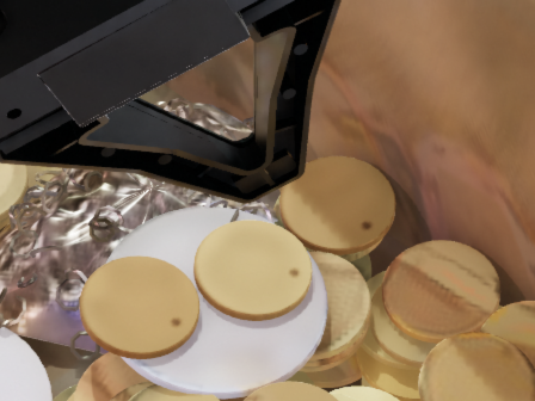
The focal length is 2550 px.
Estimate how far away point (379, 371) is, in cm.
57.6
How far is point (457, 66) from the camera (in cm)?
56.6
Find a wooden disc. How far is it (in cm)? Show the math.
Location: (241, 289)
Edges: (193, 270), (312, 270)
Apparent span = 312 - 193 = 119 px
Actual span ~ 2.7 cm
Distance = focal length * actual span / apparent span = 2550 * 2.7 / 119 = 57.9 cm
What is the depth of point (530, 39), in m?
0.547
